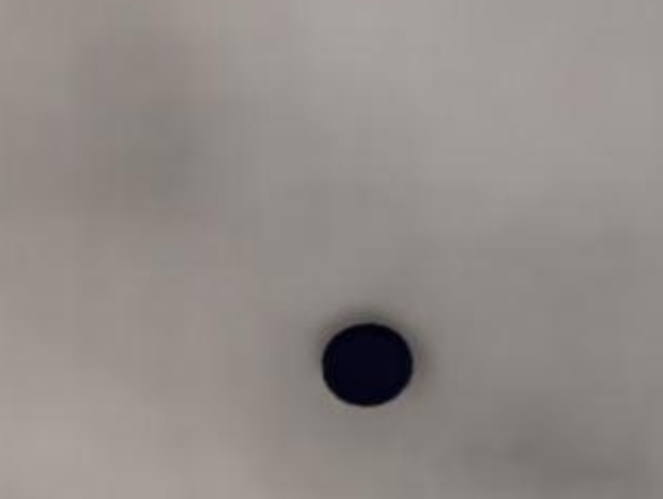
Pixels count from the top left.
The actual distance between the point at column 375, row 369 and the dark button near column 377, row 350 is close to 0.2cm.
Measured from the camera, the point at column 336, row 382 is 15.4cm away.
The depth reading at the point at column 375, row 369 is 15.4cm.
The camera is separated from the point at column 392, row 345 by 15.1cm.
